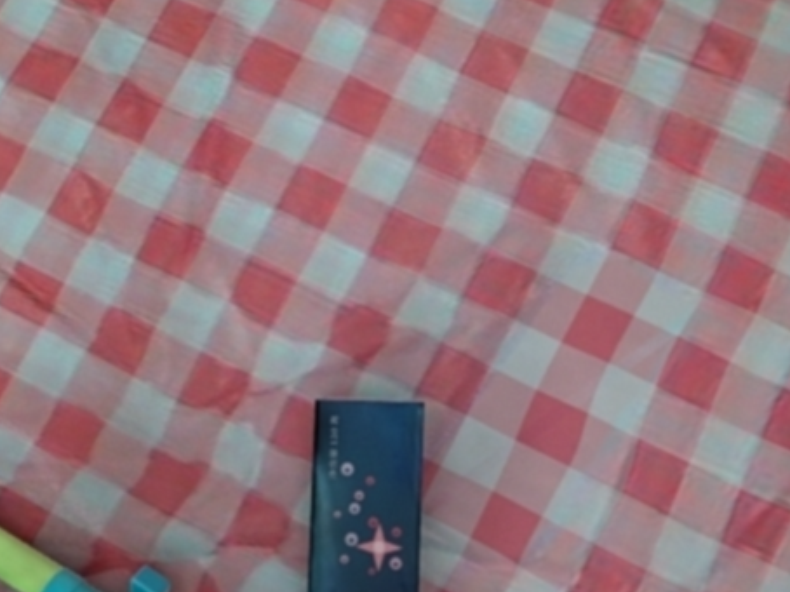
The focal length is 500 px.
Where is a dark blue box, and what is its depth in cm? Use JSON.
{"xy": [366, 518], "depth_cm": 23.5}
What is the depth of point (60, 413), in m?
0.279
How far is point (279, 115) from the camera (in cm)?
29.9
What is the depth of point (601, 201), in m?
0.290
